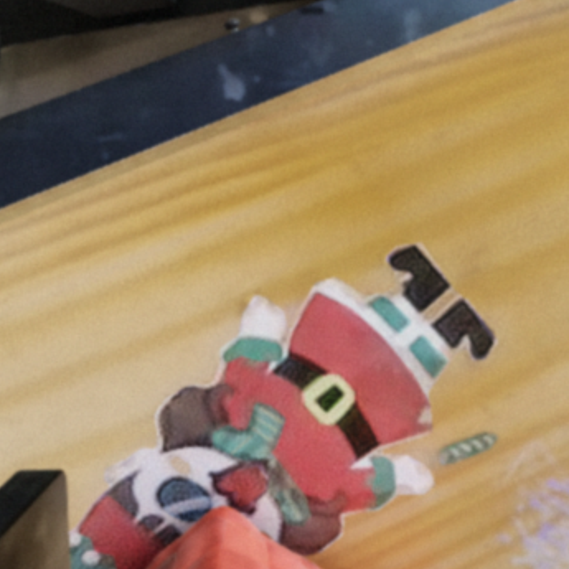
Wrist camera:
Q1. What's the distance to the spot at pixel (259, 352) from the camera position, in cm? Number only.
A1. 21.8

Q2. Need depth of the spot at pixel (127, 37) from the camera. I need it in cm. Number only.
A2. 105.9

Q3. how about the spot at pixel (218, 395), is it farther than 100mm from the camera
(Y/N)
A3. Y

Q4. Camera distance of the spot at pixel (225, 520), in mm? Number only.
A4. 220

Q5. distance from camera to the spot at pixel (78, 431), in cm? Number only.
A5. 22.4

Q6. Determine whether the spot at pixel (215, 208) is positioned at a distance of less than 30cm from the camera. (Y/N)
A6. Y

